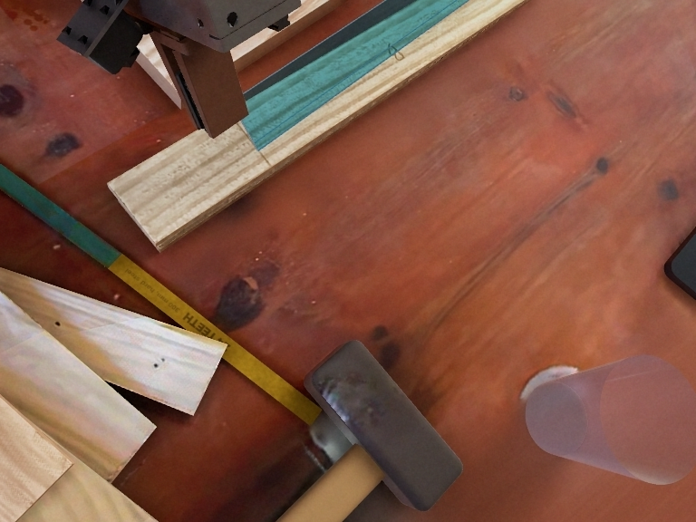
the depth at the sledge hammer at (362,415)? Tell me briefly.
It's about 32.8cm away.
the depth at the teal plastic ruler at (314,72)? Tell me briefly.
It's about 34.9cm away.
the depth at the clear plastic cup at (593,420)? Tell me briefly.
It's about 31.9cm away.
